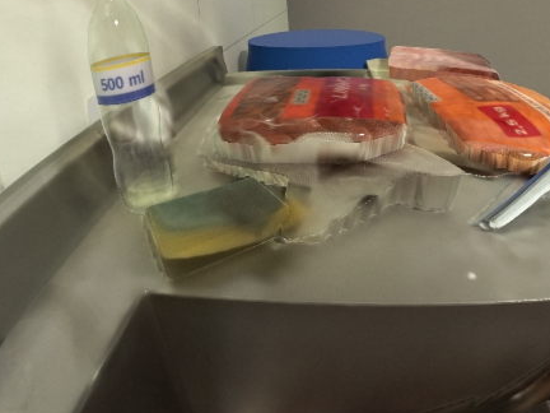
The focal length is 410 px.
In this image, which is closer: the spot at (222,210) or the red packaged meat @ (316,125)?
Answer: I'd say the spot at (222,210).
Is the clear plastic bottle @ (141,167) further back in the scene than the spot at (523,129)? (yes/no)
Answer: no
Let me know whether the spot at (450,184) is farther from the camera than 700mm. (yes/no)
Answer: no
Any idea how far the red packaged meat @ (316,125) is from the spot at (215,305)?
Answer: 217mm
